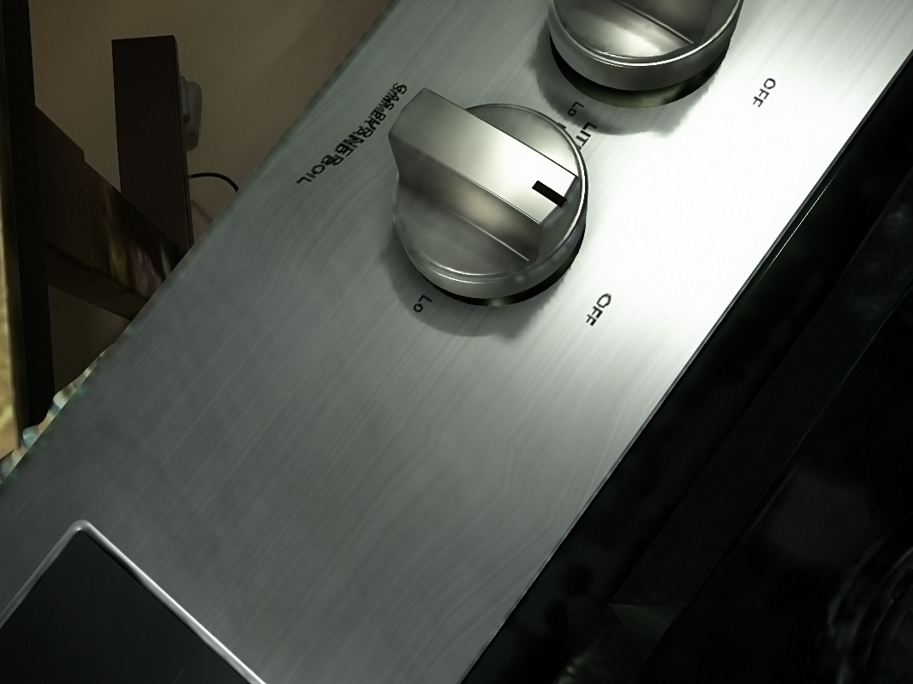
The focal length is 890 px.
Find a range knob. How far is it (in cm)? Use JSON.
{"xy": [497, 182], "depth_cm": 20.6}
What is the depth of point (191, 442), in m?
0.246
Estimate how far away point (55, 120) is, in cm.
116.3
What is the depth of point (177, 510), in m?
0.242
